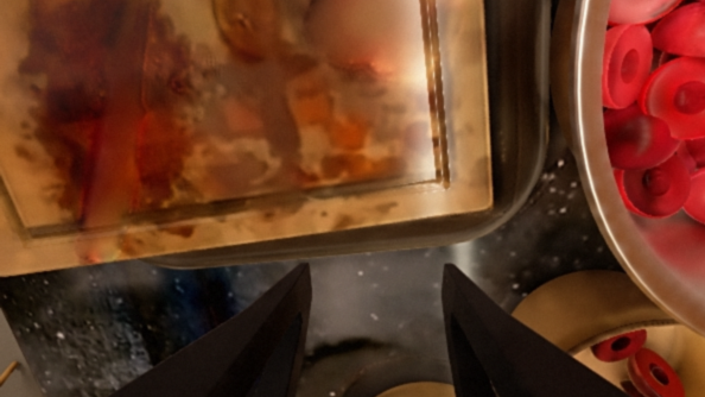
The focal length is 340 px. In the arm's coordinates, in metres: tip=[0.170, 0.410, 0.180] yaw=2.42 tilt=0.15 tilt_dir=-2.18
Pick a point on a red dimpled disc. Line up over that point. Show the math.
Red dimpled disc: at (688, 84)
Spot straight below the gripper: (381, 193)
Error right in the picture: about 0.124 m
Error up in the picture: about 0.059 m
Picture right, in the arm's axes = (cos(yaw), sin(yaw)) = (cos(2.42), sin(2.42)) = (-0.751, 0.661)
Picture up, in the arm's axes = (-sin(yaw), cos(yaw)) = (-0.661, -0.751)
Move = error right * picture right + error up * picture up = 0.124 * (-0.751, 0.661) + 0.059 * (-0.661, -0.751) = (-0.132, 0.038) m
Target = tip + move = (0.170, 0.410) + (-0.132, 0.038) = (0.038, 0.448) m
Length of the move = sqrt((-0.132)^2 + 0.038^2) = 0.137 m
Already lined up (within 0.02 m)? 0.137 >= 0.02, so no
